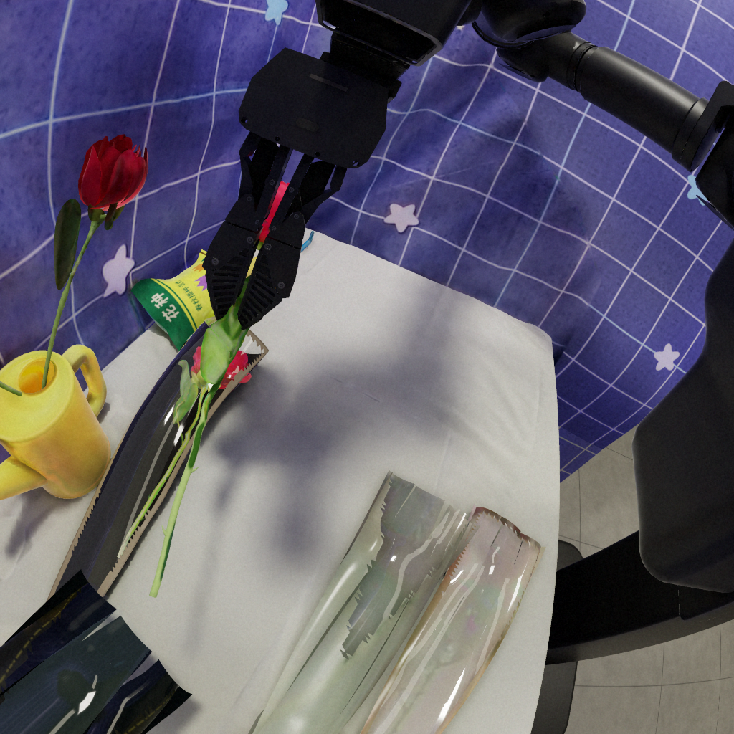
Can you tell how far pixel column 260, row 588 is from the camera, in centimetres?
~29.3 cm
From the camera, how far is the red rose seen at column 216, row 363, in centimetres?
~22.8 cm
quick check: pixel column 370, row 523 or the translucent bouquet sleeve seen at column 372, row 613 closer to cam?
the translucent bouquet sleeve seen at column 372, row 613
camera to pixel column 566, row 668 longer than camera to pixel column 276, row 97?
yes
pixel column 470, row 354 vs pixel column 304, row 203, which is further away
pixel column 470, row 354
Camera distance of pixel column 213, row 328, in centimetres?
~23.3 cm
What is the Euclidean distance between the red rose seen at column 216, row 363 and the translucent bouquet sleeve seen at column 372, row 613, in centimetres?
~25.3 cm
